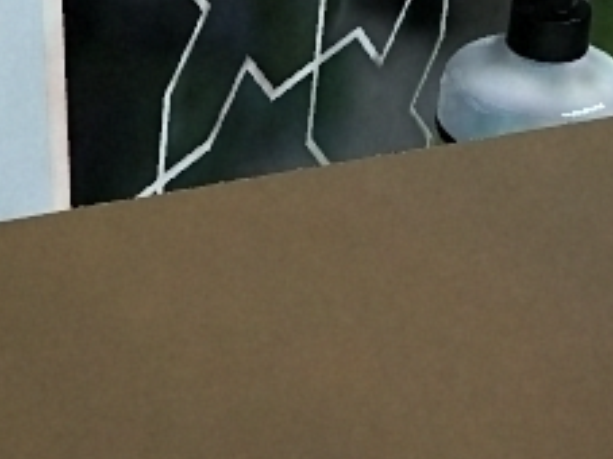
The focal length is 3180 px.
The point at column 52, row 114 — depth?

The point at column 52, row 114 sits about 87.6 centimeters away.

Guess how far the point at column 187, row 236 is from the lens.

Its depth is about 69.8 centimeters.

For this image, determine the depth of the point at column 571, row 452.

Its depth is about 70.4 centimeters.

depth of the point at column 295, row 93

Around 108.9 centimeters.

